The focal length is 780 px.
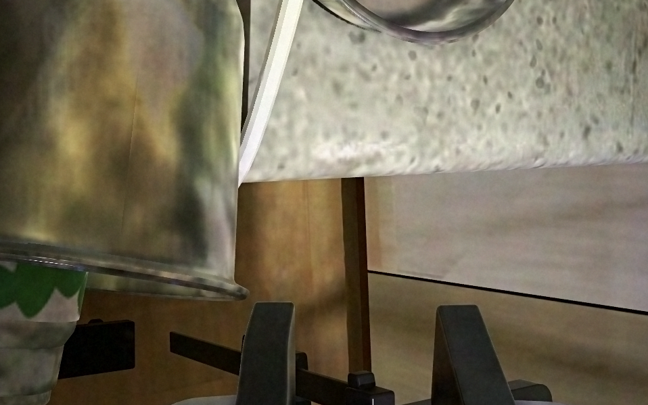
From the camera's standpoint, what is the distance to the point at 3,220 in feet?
0.448

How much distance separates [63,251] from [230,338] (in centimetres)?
118.8

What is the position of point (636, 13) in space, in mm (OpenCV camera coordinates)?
(160, -97, 400)

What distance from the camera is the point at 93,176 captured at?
0.474 ft

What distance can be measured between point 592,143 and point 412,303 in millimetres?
841

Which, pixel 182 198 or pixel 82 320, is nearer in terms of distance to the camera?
pixel 182 198

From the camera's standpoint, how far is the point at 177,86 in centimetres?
16.0

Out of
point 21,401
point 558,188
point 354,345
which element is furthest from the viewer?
point 354,345

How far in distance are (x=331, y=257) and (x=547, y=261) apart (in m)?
0.507

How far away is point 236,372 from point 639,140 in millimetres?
277

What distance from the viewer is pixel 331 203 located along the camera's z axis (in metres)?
1.412

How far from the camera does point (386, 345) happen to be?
126.3 cm

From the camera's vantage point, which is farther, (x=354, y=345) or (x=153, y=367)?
(x=354, y=345)

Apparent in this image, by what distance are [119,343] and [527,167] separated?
861 mm

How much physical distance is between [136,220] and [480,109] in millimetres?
219

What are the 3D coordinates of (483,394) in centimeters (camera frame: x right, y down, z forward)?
(2.2, 2.7, 10.9)

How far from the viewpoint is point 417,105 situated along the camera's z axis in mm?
317

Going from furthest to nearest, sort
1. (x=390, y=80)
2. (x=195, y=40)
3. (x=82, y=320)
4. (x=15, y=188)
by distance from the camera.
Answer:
(x=82, y=320), (x=390, y=80), (x=195, y=40), (x=15, y=188)

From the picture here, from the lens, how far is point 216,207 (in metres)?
0.169

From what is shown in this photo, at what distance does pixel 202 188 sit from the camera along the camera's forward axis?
164mm

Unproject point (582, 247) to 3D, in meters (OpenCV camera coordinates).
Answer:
(0.311, 0.054, 0.940)

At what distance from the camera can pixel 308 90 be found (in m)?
0.286

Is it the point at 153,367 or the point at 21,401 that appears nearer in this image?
the point at 21,401
